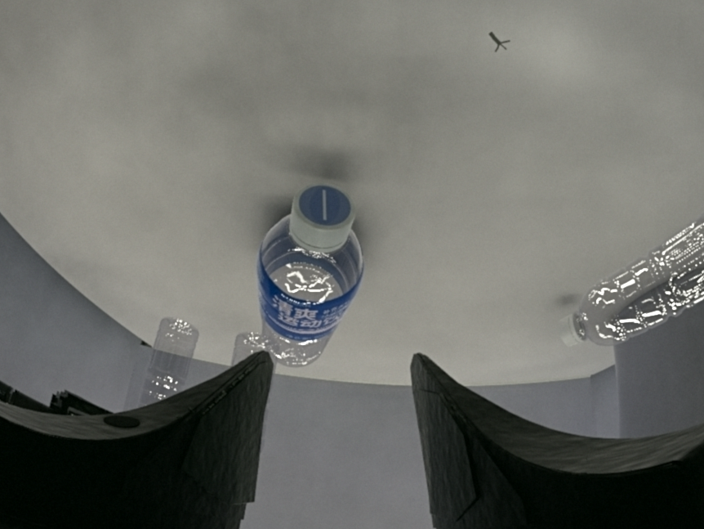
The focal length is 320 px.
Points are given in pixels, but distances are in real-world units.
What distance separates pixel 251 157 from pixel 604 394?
2.981ft

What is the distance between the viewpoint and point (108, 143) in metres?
0.155

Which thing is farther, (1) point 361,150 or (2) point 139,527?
(1) point 361,150

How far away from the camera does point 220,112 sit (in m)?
0.141

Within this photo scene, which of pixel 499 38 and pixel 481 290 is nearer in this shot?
pixel 499 38

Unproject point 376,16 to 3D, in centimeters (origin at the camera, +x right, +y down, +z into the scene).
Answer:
(0.9, -9.8, 9.8)

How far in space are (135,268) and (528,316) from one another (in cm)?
44.9

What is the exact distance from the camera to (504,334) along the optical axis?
36.7cm

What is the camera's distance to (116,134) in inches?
5.88

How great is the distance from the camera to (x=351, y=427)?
2.011 feet

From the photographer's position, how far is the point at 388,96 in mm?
130

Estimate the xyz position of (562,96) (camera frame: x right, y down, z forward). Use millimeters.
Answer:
(101, -80, 112)

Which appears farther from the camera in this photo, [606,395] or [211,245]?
[606,395]

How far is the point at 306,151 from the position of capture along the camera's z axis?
0.161m

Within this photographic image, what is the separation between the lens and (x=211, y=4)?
0.092m

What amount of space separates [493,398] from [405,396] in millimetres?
214

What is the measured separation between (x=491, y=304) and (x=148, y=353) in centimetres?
77.9
